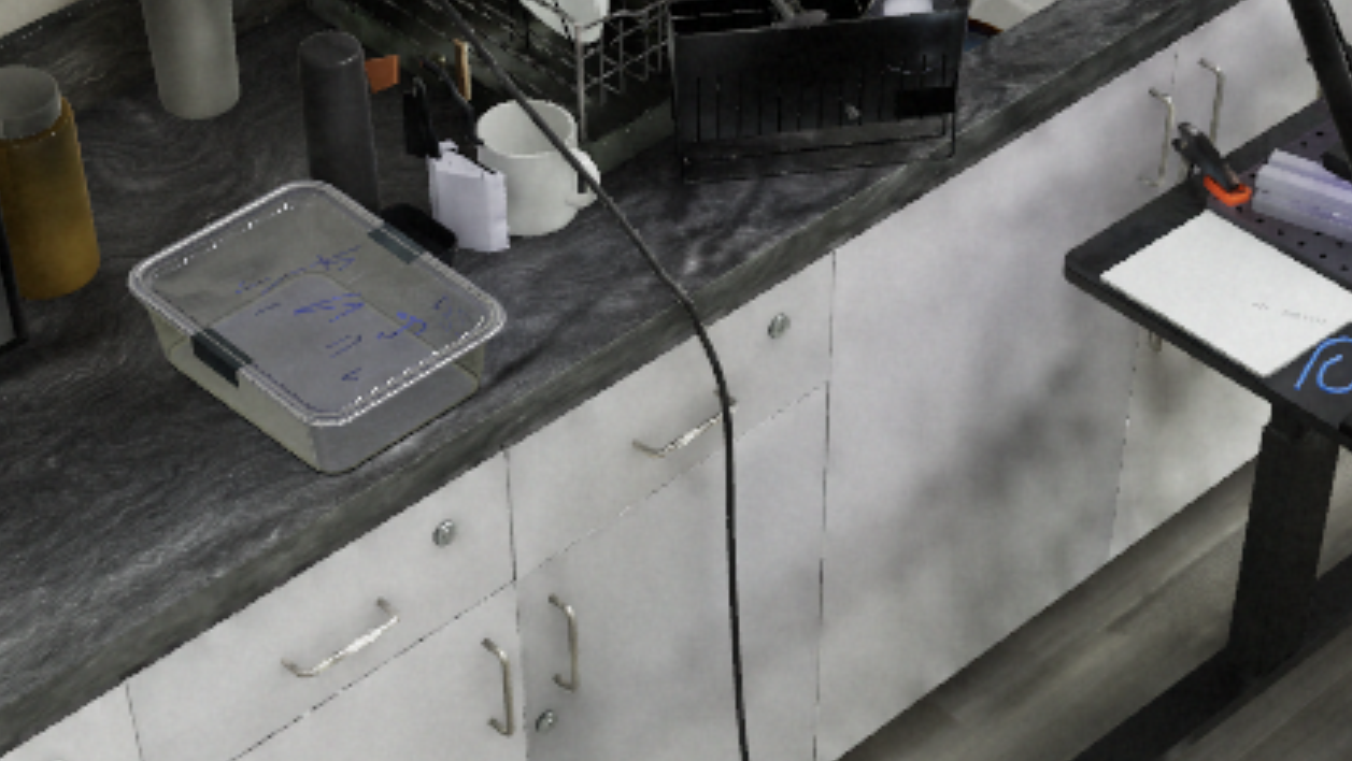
what is distance of the clear plastic container at 350,346 to the camera
In m, please.
Answer:
2.38
Is the clear plastic container at 350,346 more than 0.1 meters wide, edge to edge?
Answer:
yes
